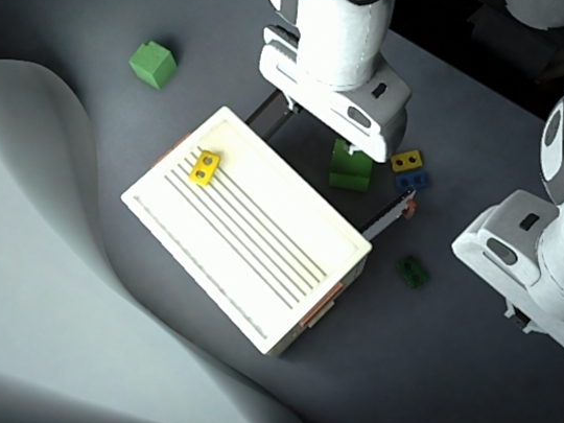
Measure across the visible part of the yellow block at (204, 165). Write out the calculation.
True size ~ 4.6 cm
Edges: (196, 183), (212, 152)
Size in pixels = sqrt((212 - 196)**2 + (183 - 152)**2) = 35 px
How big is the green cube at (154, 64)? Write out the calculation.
True size ~ 7.1 cm
Edges: (136, 51), (171, 77)
Size in pixels = sqrt((171 - 136)**2 + (77 - 51)**2) = 44 px
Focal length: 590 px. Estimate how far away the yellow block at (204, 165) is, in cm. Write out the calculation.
Depth = focal length * true size / size in pixels = 590 * 4.6 / 35 = 77.5 cm
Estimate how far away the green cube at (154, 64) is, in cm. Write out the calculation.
Depth = focal length * true size / size in pixels = 590 * 7.1 / 44 = 95.2 cm
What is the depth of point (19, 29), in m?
1.049
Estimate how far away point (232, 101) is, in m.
0.982
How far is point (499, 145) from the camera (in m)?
0.932
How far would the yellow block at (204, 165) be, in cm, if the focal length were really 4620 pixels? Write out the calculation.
Depth = focal length * true size / size in pixels = 4620 * 4.6 / 35 = 607.2 cm
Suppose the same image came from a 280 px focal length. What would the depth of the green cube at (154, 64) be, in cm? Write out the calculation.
Depth = focal length * true size / size in pixels = 280 * 7.1 / 44 = 45.2 cm
